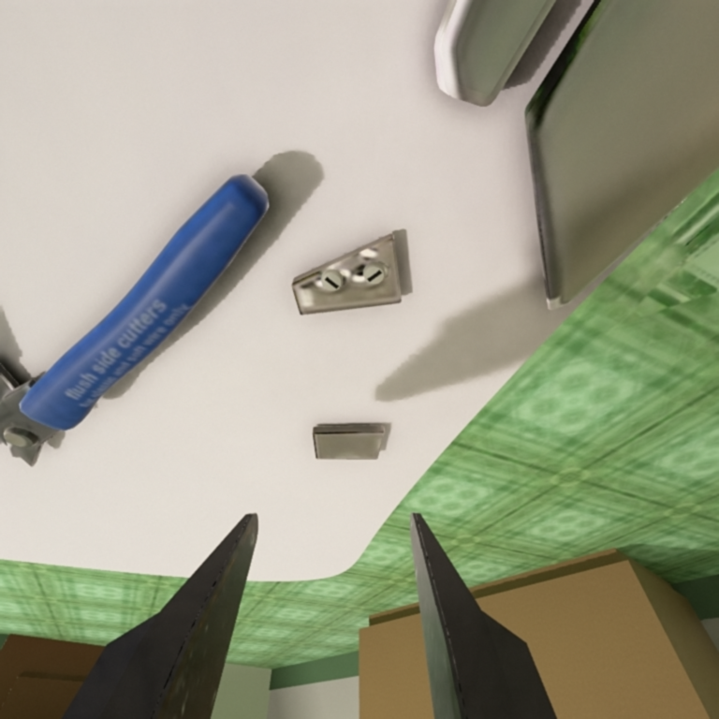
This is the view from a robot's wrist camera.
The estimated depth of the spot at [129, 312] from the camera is 7.3 centimetres.
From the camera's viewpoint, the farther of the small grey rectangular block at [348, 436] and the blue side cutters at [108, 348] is the small grey rectangular block.
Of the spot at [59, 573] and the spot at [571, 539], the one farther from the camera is the spot at [59, 573].
